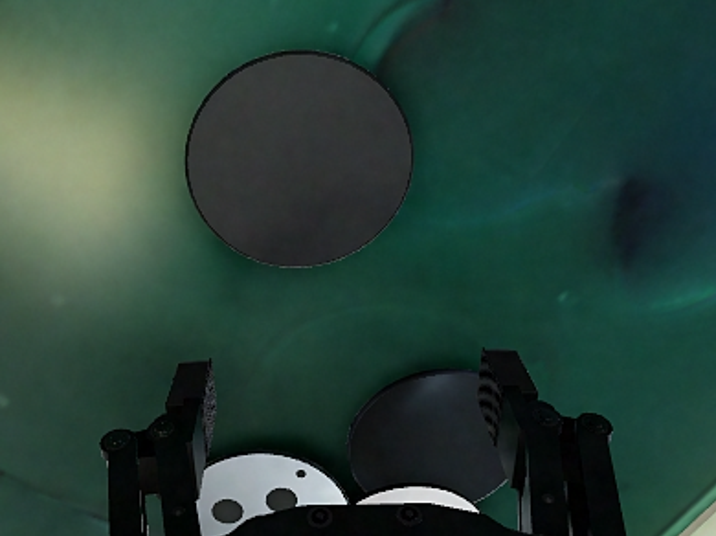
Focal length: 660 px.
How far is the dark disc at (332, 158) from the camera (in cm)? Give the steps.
Physical size ≈ 6.3 cm
Endpoints: (185, 158), (414, 158)
Size in the image = 414 - 185 = 229 px
Distance = focal length · physical size / size in the image = 660 · 6.3 / 229 = 18.2 cm
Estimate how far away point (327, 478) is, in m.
0.22
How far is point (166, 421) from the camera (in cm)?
15.0
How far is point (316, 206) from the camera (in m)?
0.19
